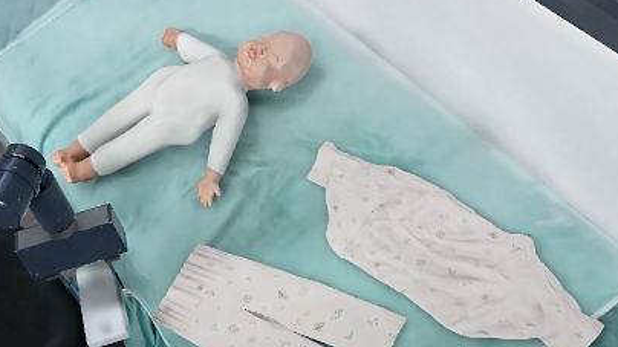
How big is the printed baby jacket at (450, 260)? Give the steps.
True size ≈ 48.5 cm
Opposite edges: (326, 192), (593, 340)
Apparent size = √((593 - 326)² + (340 - 192)²) = 305 px
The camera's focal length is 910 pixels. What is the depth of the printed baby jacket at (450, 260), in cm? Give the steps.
Depth = focal length × true size / apparent size = 910 × 48.5 / 305 = 144.7 cm
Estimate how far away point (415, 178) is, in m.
1.54
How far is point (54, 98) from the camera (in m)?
1.87
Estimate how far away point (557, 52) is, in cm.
125.4
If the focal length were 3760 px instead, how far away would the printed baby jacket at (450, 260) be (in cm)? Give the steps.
Depth = focal length × true size / apparent size = 3760 × 48.5 / 305 = 597.9 cm
